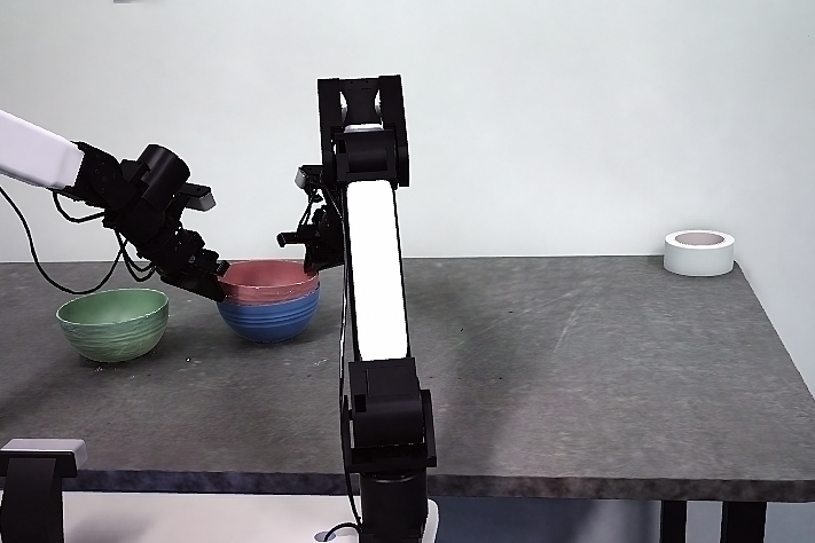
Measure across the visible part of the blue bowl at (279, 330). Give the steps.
Real span ~ 12.2 cm
Opposite edges: (228, 326), (316, 309)
Span in pixels = sqrt((316 - 228)**2 + (326 - 309)**2) = 90 px
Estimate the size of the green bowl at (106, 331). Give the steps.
Real span ~ 13.5 cm
Opposite edges: (59, 326), (166, 326)
Span in pixels = 166 - 59 = 107 px
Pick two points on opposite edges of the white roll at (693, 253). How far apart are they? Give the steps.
Real span ~ 10.5 cm
Opposite edges: (664, 253), (733, 253)
Span in pixels = 733 - 664 = 69 px
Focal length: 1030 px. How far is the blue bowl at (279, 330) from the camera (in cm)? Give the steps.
Depth = focal length * real span / span in pixels = 1030 * 12.2 / 90 = 139.6 cm
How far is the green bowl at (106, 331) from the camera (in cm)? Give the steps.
Depth = focal length * real span / span in pixels = 1030 * 13.5 / 107 = 130.0 cm
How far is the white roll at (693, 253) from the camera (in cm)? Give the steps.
Depth = focal length * real span / span in pixels = 1030 * 10.5 / 69 = 156.7 cm
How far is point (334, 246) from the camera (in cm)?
138.2
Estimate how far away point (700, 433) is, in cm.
111.6
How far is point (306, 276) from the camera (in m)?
1.473
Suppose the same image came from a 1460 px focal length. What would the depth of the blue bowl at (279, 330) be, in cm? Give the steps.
Depth = focal length * real span / span in pixels = 1460 * 12.2 / 90 = 197.9 cm
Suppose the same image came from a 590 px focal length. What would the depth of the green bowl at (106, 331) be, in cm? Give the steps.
Depth = focal length * real span / span in pixels = 590 * 13.5 / 107 = 74.4 cm
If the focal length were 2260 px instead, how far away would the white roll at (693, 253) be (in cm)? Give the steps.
Depth = focal length * real span / span in pixels = 2260 * 10.5 / 69 = 343.9 cm
